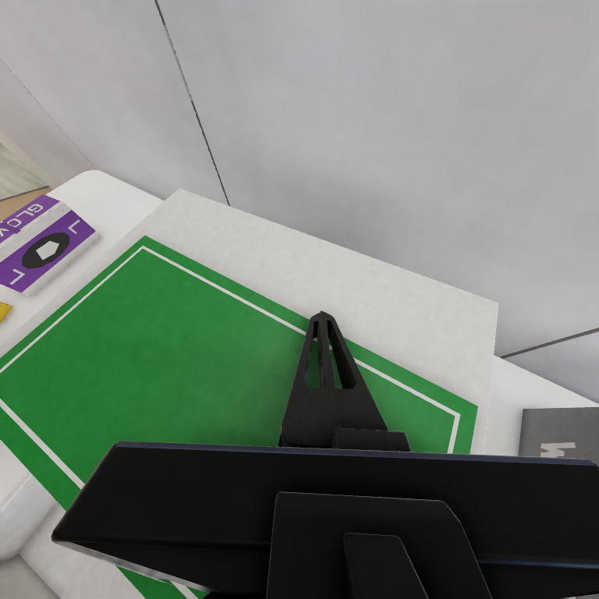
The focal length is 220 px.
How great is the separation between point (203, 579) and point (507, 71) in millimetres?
204

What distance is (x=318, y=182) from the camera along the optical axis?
20.9cm

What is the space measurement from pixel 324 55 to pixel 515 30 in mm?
95

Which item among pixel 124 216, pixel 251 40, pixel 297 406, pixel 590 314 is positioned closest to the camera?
pixel 297 406

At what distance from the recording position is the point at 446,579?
28mm

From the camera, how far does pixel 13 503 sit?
0.16m

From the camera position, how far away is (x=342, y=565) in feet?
0.10

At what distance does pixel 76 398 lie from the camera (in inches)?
4.40

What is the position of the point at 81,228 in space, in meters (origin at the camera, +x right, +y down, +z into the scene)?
(-0.337, -0.109, 0.338)

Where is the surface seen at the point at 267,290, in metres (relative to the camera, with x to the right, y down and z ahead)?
(-0.021, -0.006, 0.144)

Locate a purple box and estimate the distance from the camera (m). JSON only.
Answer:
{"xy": [41, 251], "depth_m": 0.306}

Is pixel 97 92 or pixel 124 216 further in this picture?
pixel 124 216

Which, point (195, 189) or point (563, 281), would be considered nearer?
point (563, 281)

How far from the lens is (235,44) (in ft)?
0.51

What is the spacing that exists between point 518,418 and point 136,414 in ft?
1.14

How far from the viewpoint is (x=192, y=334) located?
0.13 meters

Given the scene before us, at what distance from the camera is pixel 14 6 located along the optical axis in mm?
232

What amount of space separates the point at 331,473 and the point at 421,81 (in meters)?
0.19
